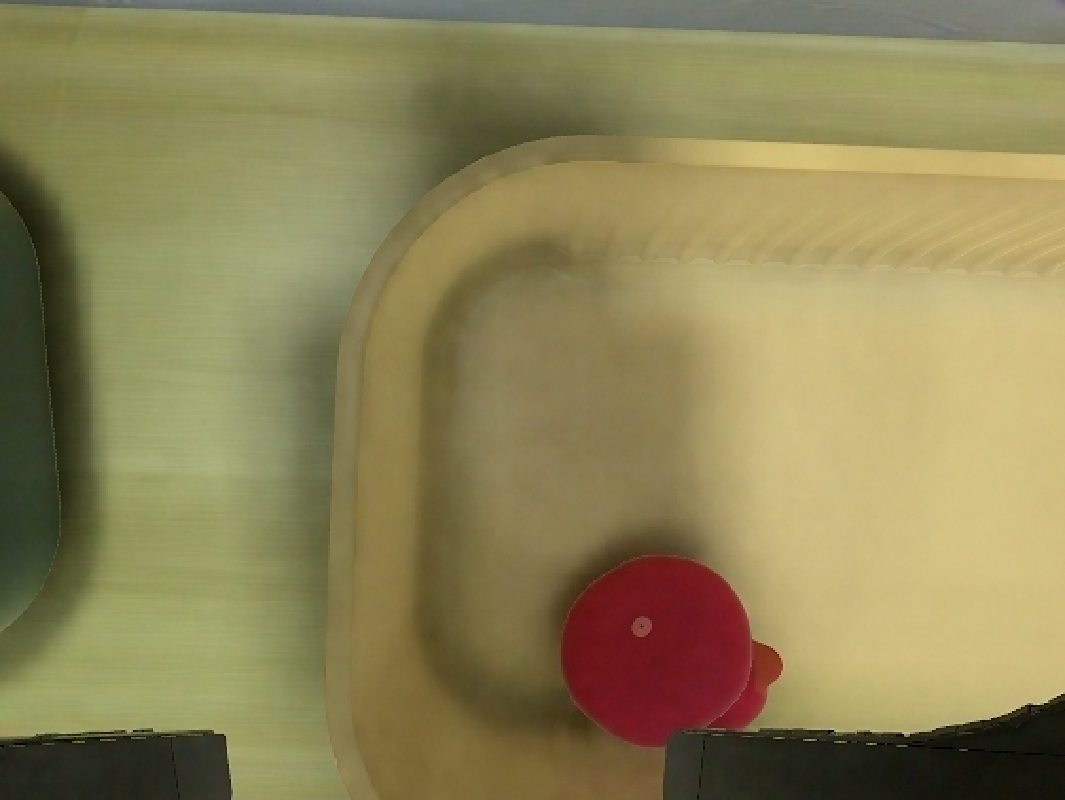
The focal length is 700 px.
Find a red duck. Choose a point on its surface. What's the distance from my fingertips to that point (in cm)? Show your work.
Where the fingertips would meet: pixel (444, 718), depth ≈ 9.9 cm
Red duck: pixel (624, 632), depth ≈ 17.4 cm
Forward = object depth - fingertip depth = 17.4 - 9.9 = 7.5 cm
Right of the fingertips ≈ 3.9 cm
Down from the fingertips ≈ 1.8 cm
Total distance = √(forward² + right² + down²) = √(7.5² + 3.9² + 1.8²) = 8.6 cm
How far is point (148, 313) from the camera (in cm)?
20.0
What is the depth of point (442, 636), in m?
0.198
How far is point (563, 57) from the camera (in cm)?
20.3
